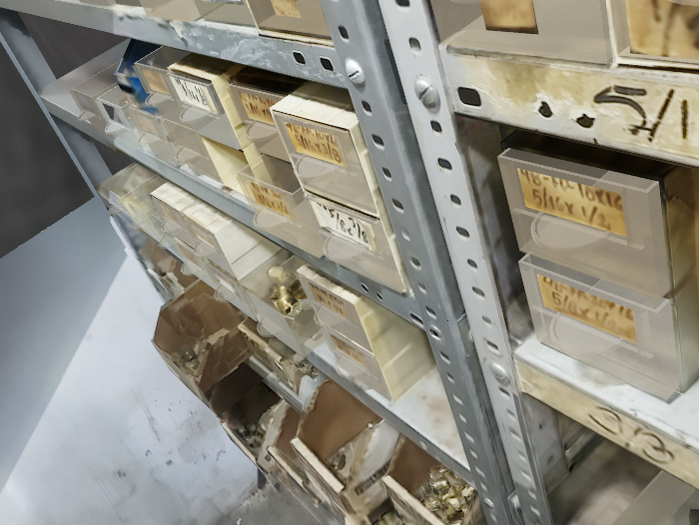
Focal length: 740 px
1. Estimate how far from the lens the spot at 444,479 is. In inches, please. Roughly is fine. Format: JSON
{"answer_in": 34}
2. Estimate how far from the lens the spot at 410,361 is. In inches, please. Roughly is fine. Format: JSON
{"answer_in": 29}
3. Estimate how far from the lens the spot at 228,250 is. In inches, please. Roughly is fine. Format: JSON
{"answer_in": 33}
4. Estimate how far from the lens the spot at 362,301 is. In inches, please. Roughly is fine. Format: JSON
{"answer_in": 26}
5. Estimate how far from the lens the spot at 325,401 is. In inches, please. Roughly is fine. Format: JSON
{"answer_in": 37}
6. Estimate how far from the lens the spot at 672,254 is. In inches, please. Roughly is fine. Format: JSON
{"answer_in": 14}
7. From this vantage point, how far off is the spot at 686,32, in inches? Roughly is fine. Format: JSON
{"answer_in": 10}
